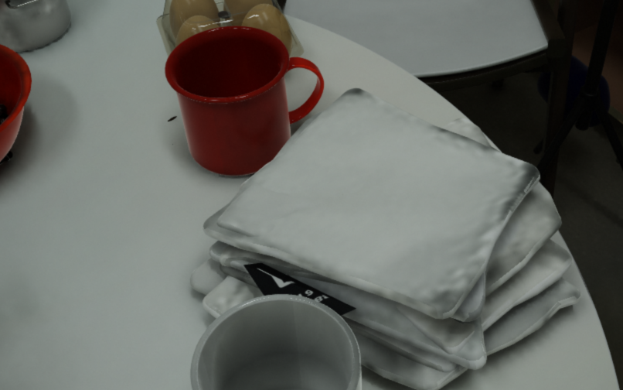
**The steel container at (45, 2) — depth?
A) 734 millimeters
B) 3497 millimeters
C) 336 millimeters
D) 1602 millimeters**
A

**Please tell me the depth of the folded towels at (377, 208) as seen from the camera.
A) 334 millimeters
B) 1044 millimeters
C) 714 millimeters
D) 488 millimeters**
D

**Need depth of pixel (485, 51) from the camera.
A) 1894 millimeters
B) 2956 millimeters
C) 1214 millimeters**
C

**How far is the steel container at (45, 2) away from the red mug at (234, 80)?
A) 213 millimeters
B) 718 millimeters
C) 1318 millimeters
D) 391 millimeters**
A

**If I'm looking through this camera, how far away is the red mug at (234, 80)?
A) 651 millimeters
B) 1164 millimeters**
A

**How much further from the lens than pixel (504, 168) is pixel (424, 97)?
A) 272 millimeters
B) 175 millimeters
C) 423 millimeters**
B

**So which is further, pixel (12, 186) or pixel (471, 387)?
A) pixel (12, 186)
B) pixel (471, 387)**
A

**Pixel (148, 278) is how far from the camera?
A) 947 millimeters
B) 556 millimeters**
B

